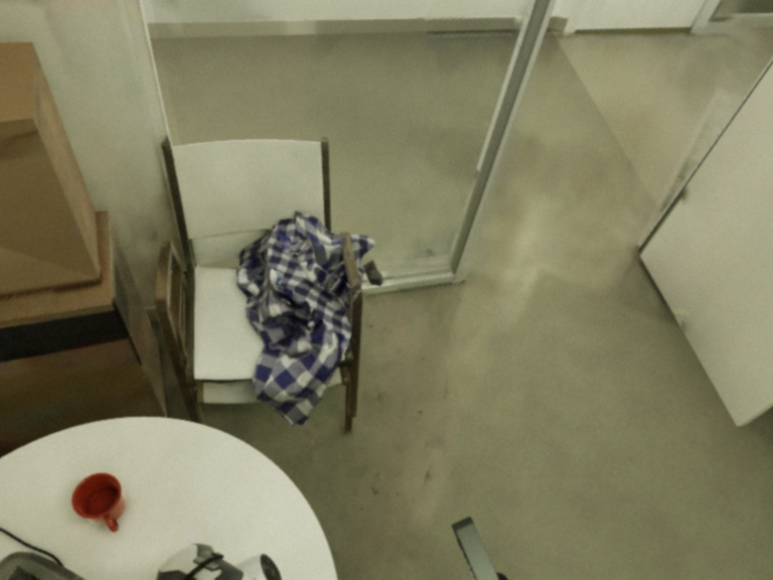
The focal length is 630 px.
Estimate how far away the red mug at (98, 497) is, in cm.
130.8
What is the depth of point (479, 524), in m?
2.193
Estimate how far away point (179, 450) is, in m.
1.444
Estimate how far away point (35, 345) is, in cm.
165.2
